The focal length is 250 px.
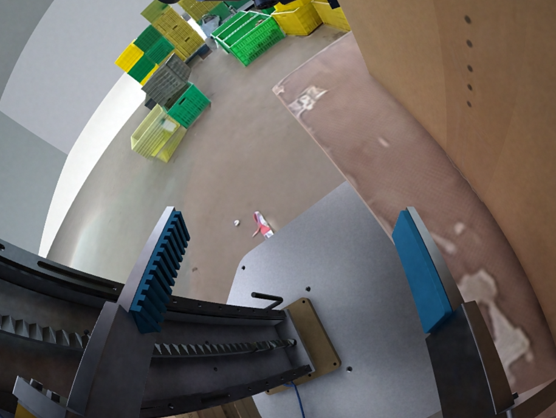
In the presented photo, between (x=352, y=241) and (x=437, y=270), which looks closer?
(x=437, y=270)

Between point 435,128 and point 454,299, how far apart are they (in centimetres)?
14.6

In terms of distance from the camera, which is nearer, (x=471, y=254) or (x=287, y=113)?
(x=471, y=254)

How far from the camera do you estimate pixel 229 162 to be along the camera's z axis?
154.3cm

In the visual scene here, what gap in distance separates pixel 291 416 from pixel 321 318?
24.2 cm

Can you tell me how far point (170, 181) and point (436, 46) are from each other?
2029 millimetres

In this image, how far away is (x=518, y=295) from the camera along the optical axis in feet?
0.335

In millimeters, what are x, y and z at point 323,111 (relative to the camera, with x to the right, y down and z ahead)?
(48, -103, 249)

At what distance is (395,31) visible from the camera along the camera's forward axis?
0.119 meters

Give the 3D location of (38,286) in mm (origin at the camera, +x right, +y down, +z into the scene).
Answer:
(-219, 73, 149)

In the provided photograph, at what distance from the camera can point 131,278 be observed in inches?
2.85

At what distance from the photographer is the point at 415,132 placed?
184 mm

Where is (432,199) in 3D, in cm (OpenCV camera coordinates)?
(11.2, -0.6, 15.9)

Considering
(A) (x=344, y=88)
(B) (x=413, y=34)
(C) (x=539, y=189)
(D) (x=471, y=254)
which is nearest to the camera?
(C) (x=539, y=189)

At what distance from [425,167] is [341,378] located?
0.439m

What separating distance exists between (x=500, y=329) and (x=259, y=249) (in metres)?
0.567

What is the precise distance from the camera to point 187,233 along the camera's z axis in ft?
0.347

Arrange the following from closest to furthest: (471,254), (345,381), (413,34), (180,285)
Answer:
(413,34)
(471,254)
(345,381)
(180,285)

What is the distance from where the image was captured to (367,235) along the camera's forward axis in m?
0.503

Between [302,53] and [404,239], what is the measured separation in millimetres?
1974

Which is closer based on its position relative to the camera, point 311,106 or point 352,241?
point 311,106

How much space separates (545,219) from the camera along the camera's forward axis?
6.9 centimetres

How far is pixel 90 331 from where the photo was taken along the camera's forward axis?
7.17 inches
